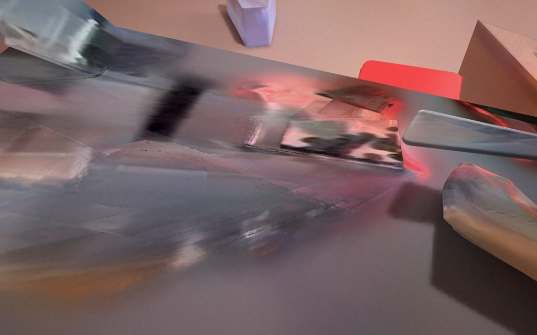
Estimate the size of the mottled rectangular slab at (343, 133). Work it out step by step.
Real size ≈ 26.3 cm
Edge pixels: (287, 125), (400, 143)
Size in pixels = √((400 − 287)² + (143 − 125)²) = 114 px
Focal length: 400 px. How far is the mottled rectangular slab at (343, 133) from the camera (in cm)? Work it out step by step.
Distance = focal length × real size ÷ size in pixels = 400 × 26.3 ÷ 114 = 92.3 cm
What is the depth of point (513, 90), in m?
1.399
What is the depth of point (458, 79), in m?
1.306
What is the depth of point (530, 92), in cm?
132.1
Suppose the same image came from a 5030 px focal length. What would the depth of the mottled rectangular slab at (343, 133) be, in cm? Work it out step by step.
Distance = focal length × real size ÷ size in pixels = 5030 × 26.3 ÷ 114 = 1160.4 cm
